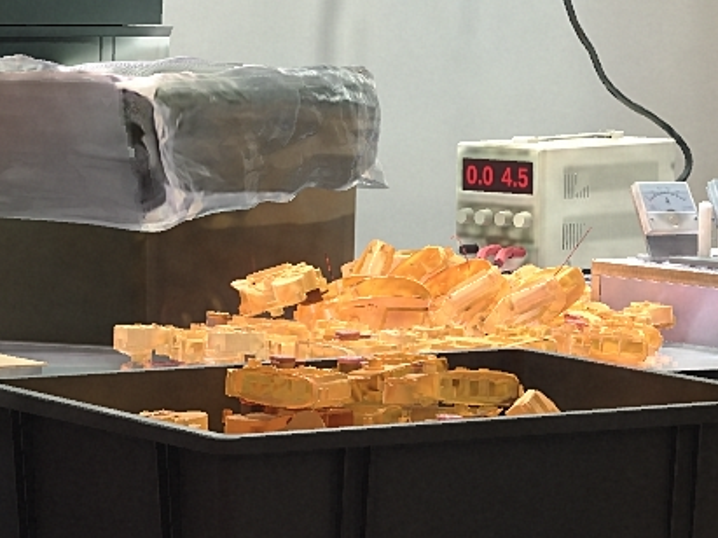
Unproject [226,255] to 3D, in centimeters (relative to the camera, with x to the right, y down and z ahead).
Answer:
(-12.5, -1.2, 383.7)

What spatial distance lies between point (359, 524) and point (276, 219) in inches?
39.06

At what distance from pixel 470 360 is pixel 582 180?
127.1 cm

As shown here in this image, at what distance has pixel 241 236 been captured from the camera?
3.87 m

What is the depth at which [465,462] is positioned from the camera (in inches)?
119.06

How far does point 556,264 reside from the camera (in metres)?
4.70

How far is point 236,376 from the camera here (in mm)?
3278

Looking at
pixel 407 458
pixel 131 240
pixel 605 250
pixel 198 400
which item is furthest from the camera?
pixel 605 250

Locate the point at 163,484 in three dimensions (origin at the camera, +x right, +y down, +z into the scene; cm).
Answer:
(-14.3, 15.8, 298.2)

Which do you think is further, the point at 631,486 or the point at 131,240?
the point at 131,240

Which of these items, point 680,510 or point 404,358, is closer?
point 680,510

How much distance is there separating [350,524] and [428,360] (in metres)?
0.39

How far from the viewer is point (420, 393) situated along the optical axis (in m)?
3.26

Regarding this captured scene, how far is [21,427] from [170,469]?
0.745 feet

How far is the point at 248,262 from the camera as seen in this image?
12.747ft

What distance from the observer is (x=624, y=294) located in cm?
396.0

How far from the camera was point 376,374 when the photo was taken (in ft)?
10.89
